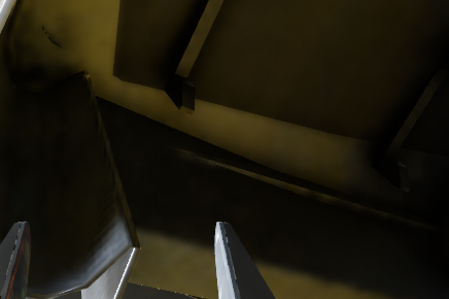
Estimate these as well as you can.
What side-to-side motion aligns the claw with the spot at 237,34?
Right by 0.047 m.
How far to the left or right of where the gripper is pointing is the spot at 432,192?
Right by 0.159 m.
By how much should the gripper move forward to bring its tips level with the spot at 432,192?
0.173 m.
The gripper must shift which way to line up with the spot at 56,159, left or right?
Left.
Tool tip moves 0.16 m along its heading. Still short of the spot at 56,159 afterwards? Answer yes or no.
No.
